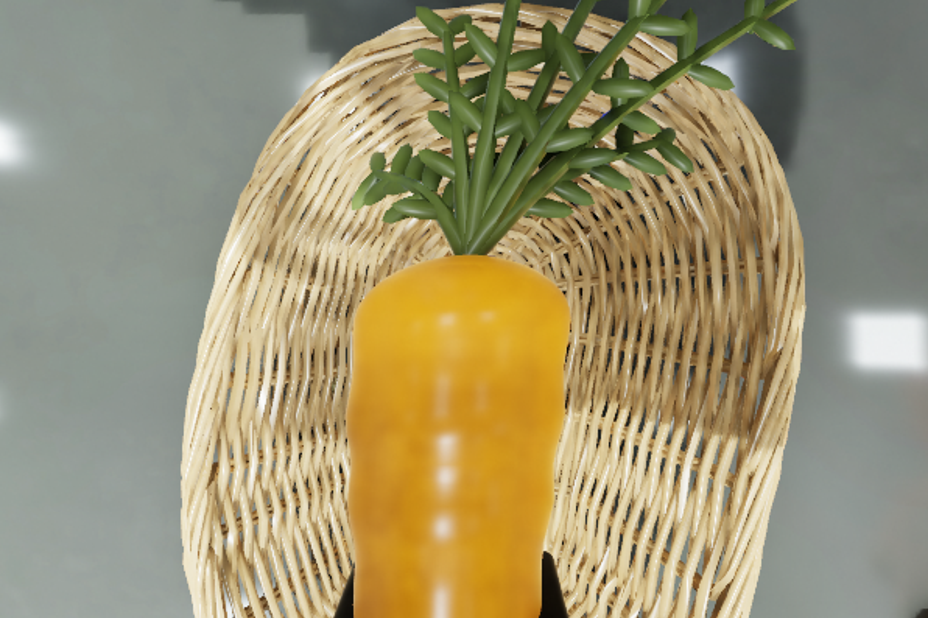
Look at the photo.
how far from the wicker basket at pixel column 731, row 612 are the gripper tips right now
A rough figure will do.
=> 3 in
